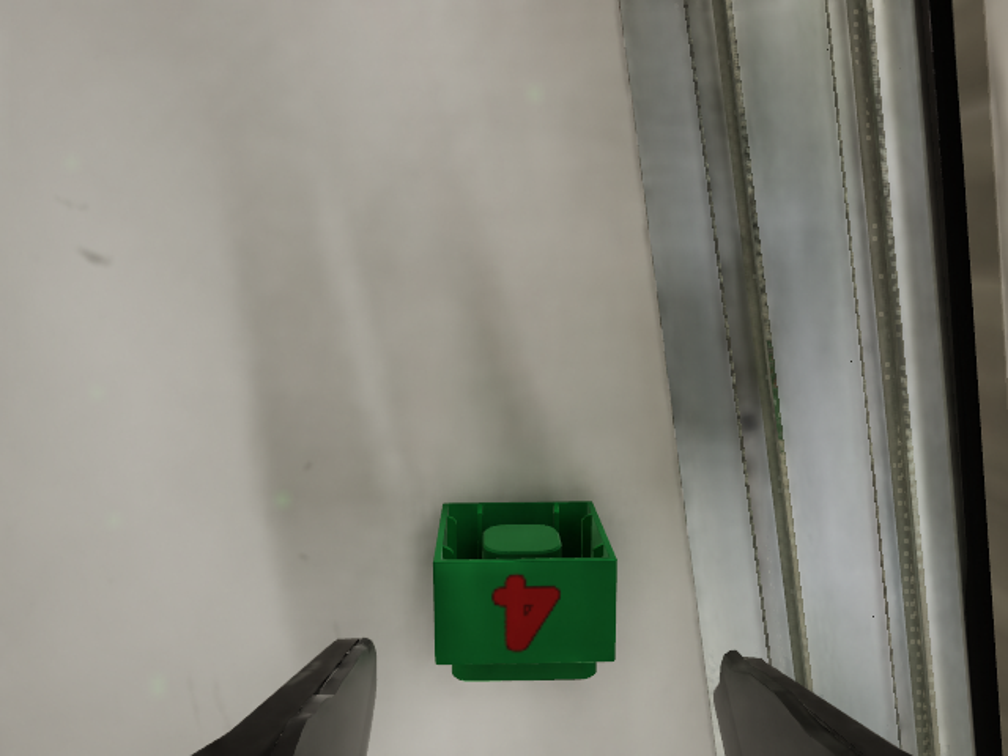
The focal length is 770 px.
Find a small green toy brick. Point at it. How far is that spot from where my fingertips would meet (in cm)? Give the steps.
Where the fingertips would meet: pixel (544, 643), depth: about 12.1 cm
Small green toy brick: pixel (559, 585), depth: about 13.3 cm
Ahead = object depth - fingertip depth = 13.3 - 12.1 = 1.2 cm
Right of the fingertips: about 0.3 cm
Down from the fingertips: about -0.6 cm
Straight-line distance = sqrt(ahead^2 + right^2 + down^2) = sqrt(1.2^2 + 0.3^2 + (-0.6)^2) = 1.4 cm
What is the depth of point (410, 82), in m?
0.150
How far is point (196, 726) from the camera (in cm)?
17.1
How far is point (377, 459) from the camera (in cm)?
16.2
